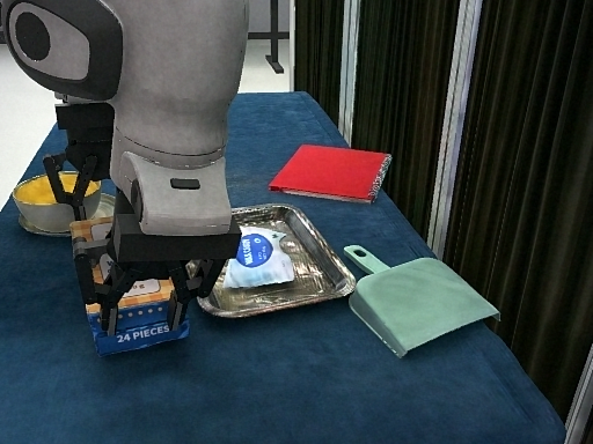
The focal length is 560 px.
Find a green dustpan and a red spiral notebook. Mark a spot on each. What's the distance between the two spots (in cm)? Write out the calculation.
Green dustpan: at (426, 302), depth ~ 63.0 cm
Red spiral notebook: at (329, 176), depth ~ 98.1 cm
Gap across the image ~ 19.2 cm
Depth gap = 98.1 - 63.0 = 35.1 cm
Total distance = sqrt(gap across the image**2 + depth gap**2) = sqrt(19.2**2 + 35.1**2) = 40.0 cm
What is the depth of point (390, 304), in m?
0.626
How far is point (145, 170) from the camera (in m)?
0.405
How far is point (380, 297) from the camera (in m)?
0.635
